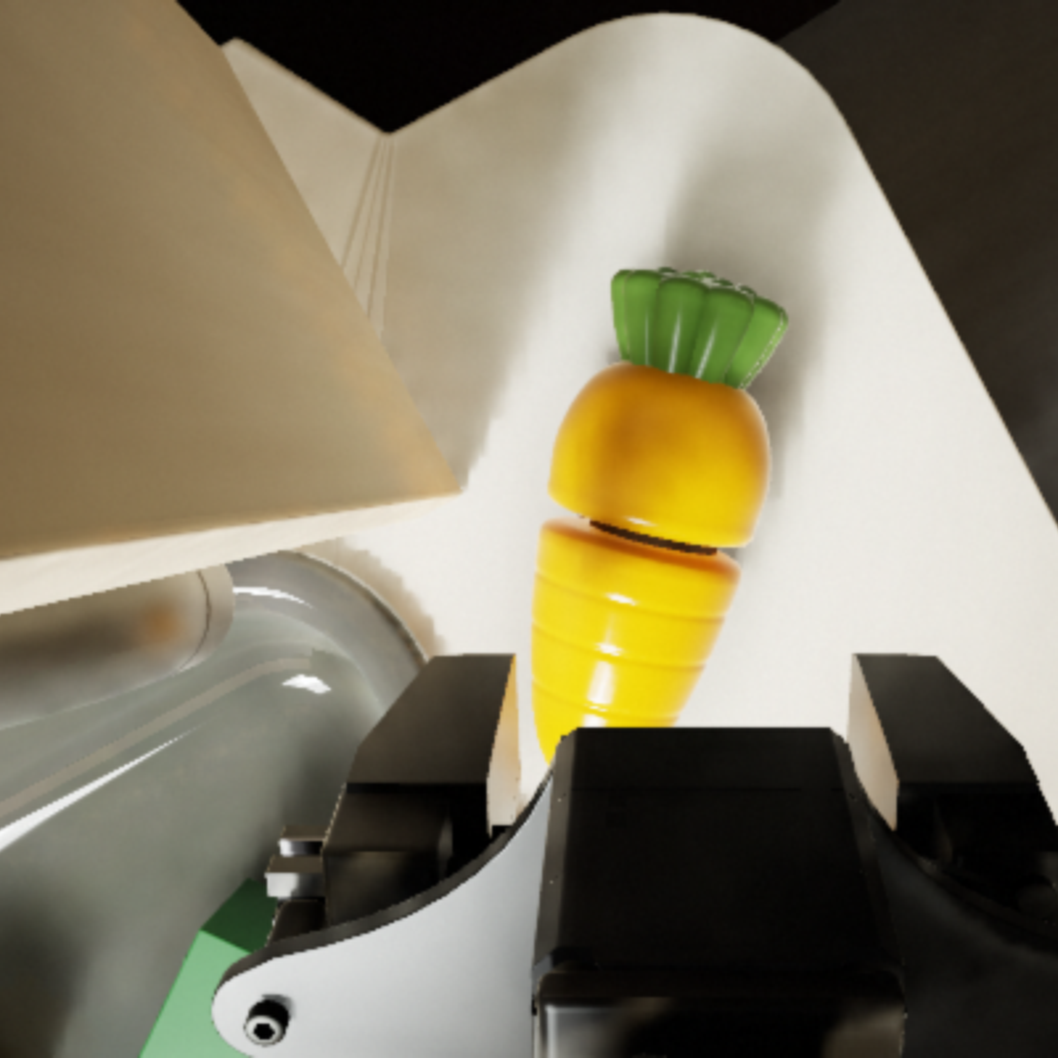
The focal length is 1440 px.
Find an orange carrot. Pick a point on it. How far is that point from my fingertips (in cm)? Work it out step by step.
Where the fingertips would meet: at (682, 708), depth ~ 21.4 cm
Orange carrot: at (657, 588), depth ~ 23.6 cm
Ahead = object depth - fingertip depth = 23.6 - 21.4 = 2.2 cm
Right of the fingertips ~ -0.4 cm
Down from the fingertips ~ -1.7 cm
Straight-line distance = sqrt(ahead**2 + right**2 + down**2) = sqrt(2.2**2 + (-0.4)**2 + (-1.7)**2) = 2.8 cm
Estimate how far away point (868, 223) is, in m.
0.270
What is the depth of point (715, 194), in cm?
26.9
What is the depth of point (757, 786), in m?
0.129
